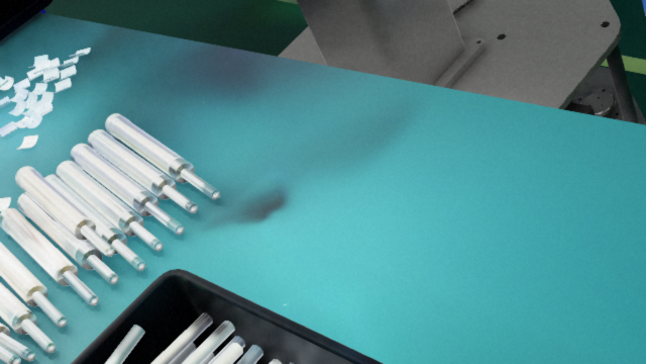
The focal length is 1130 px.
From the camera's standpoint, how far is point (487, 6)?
163.1 centimetres

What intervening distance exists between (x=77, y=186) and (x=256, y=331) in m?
0.282

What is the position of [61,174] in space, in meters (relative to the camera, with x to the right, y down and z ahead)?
(-0.191, -0.006, 0.825)

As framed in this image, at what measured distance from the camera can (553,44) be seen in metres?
1.501

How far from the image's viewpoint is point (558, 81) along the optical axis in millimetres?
1438

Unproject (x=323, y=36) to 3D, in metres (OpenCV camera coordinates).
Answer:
(0.001, -0.192, 1.502)

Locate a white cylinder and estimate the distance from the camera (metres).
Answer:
(64,275), 0.735 metres

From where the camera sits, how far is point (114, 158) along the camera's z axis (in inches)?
32.08

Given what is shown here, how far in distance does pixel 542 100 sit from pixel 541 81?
0.041m

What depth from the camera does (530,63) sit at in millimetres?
1490

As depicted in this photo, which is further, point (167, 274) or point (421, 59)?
point (421, 59)

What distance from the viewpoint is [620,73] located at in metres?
1.528

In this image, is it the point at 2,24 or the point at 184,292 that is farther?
the point at 2,24

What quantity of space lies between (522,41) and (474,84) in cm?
9.7

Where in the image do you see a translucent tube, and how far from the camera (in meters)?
[132, 221], 0.750 meters

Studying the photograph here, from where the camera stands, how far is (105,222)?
755mm

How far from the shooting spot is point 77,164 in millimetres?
837

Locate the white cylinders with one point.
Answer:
(228,353)

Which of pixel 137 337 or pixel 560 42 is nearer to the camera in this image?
pixel 137 337

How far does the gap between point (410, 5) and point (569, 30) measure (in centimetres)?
22.8
